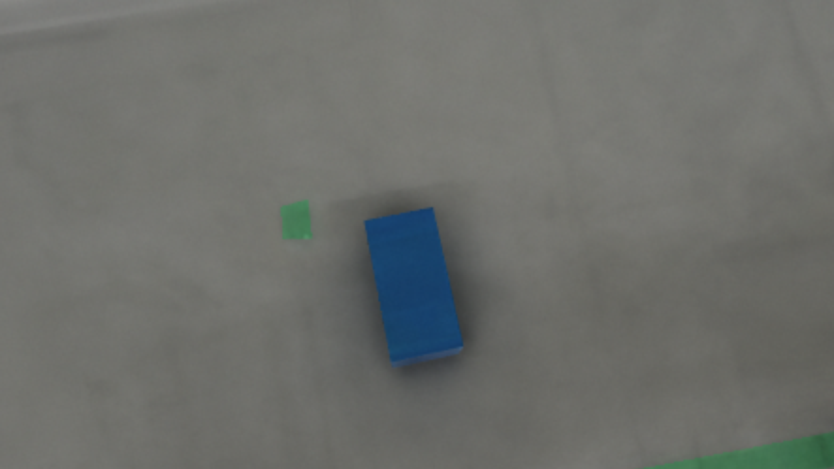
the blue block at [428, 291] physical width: 40 mm
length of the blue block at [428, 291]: 82 mm
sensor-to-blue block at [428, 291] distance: 414 mm
